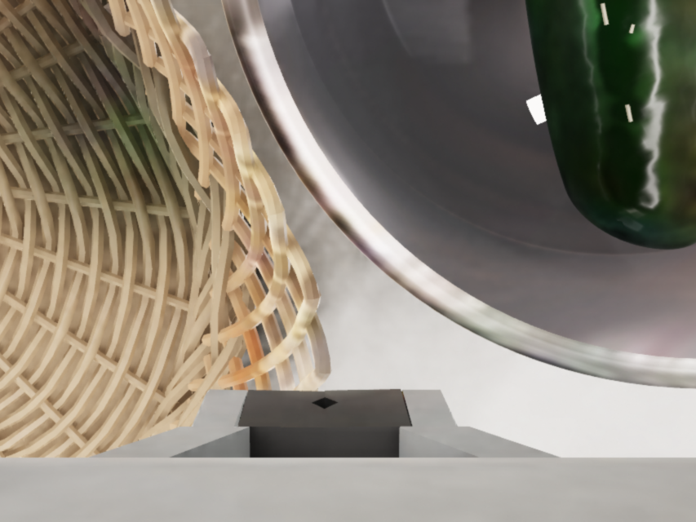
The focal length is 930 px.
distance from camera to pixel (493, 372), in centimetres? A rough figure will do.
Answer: about 26 centimetres
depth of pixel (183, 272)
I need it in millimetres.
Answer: about 245 millimetres
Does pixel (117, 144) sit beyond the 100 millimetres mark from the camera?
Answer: yes
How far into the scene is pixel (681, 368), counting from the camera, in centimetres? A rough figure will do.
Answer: about 16 centimetres
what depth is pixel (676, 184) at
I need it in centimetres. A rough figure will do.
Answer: about 18 centimetres
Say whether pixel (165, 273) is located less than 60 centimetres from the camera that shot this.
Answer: yes
